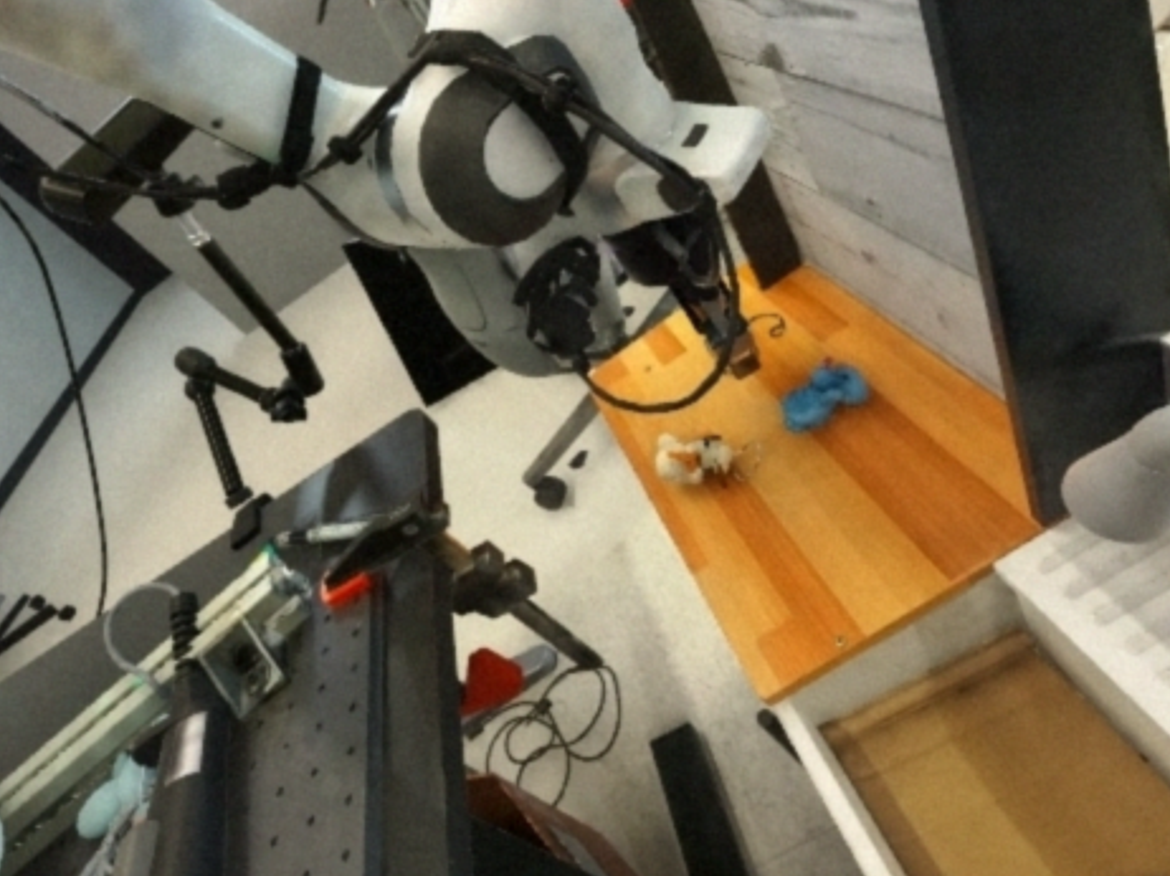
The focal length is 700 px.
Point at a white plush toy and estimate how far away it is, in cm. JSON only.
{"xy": [700, 456], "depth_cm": 57.4}
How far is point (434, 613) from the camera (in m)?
0.43
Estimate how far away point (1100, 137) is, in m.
0.28
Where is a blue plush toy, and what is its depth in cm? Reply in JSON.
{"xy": [804, 416], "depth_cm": 53.9}
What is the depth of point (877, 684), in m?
0.46
